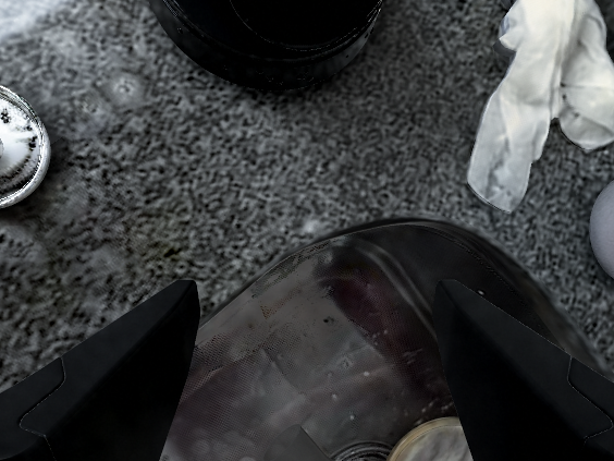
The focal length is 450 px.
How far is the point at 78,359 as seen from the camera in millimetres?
70

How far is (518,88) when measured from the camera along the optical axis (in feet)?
0.637

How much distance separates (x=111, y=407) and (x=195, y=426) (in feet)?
0.965

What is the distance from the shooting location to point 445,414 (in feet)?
1.210

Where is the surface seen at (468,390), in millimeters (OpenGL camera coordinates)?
(31, -30, -83)

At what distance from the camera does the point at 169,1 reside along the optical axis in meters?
0.156

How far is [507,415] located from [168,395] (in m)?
0.061

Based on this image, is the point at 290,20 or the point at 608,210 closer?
the point at 290,20

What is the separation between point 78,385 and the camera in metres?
0.064

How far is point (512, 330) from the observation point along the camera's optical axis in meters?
0.077

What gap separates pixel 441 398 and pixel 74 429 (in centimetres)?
35.9

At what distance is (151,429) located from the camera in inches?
3.18

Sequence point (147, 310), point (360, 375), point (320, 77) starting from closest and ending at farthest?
point (147, 310) < point (320, 77) < point (360, 375)

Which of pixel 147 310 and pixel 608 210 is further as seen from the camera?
pixel 608 210

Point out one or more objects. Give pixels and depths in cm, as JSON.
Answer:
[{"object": "white crumpled cloth", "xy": [573, 49], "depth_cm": 20.1}]

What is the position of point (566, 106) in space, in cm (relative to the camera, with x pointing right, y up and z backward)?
(11.9, 5.7, -20.4)

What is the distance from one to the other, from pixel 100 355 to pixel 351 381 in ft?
1.026

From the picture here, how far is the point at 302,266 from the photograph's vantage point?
343 millimetres
